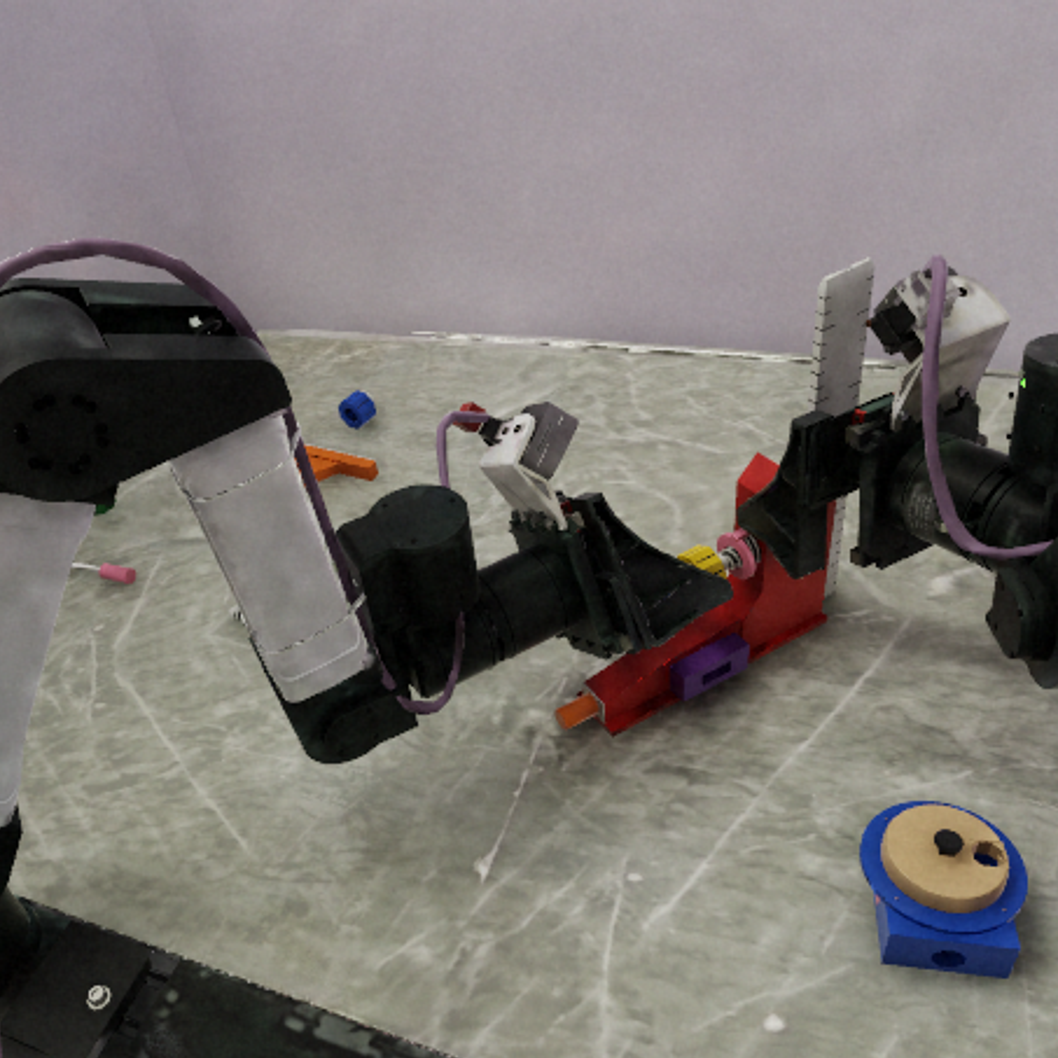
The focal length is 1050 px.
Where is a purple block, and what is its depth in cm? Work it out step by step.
Position in the image: (725, 652)
Edge pixels: (670, 687), (749, 645)
Span in the image = sqrt((749 - 670)^2 + (687 - 645)^2) = 89 px
Real span: about 5.9 cm
Distance = focal length * real span / span in the image = 1050 * 5.9 / 89 = 69.6 cm
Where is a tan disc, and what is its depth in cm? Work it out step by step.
Position in the image: (921, 872)
Edge pixels: (931, 969), (951, 806)
Span in the image = sqrt((951 - 931)^2 + (969 - 806)^2) = 164 px
Real span: about 8.5 cm
Distance = focal length * real span / span in the image = 1050 * 8.5 / 164 = 54.4 cm
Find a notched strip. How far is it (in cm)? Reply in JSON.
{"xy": [844, 360], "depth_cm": 62.8}
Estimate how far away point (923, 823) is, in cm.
56.5
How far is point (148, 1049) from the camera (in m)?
0.587
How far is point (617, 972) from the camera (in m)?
0.577
